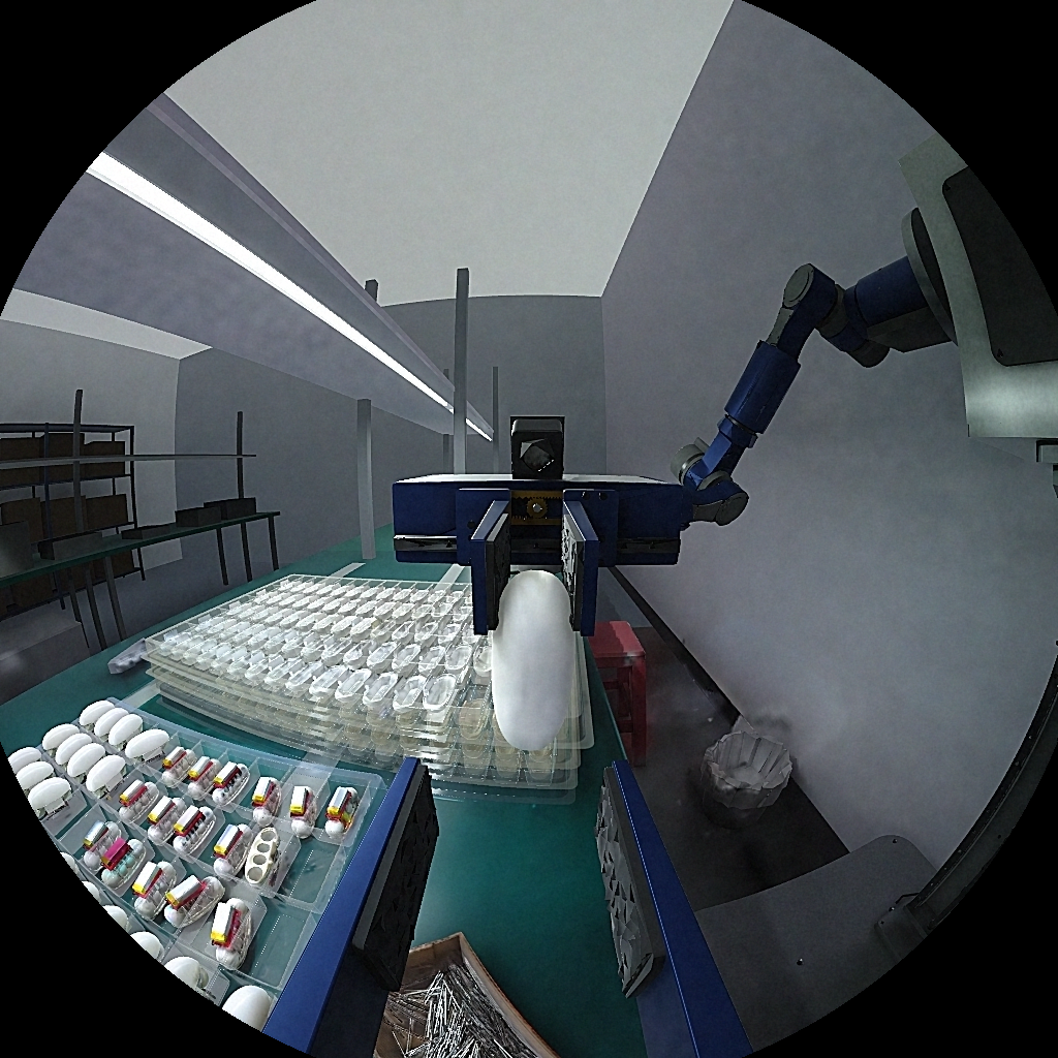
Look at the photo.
[request] Width of the lid near (525,714) please. Report lengths in centimetres. Tell me briefly.
[reply] Roughly 2.4 centimetres.
[request] Give me the depth of the lid near (525,714). Report lengths in centimetres. Tell me briefly.
[reply] 10.1 centimetres or so.
[request] How far into the scene is the waste bin near (732,804), counting from the camera (centimetres)? Tell me briefly.
[reply] Roughly 80.1 centimetres from the viewpoint.
[request] Depth reading at the stool near (627,657) (centimetres)? Tell me briefly.
[reply] Its depth is about 117.4 centimetres.
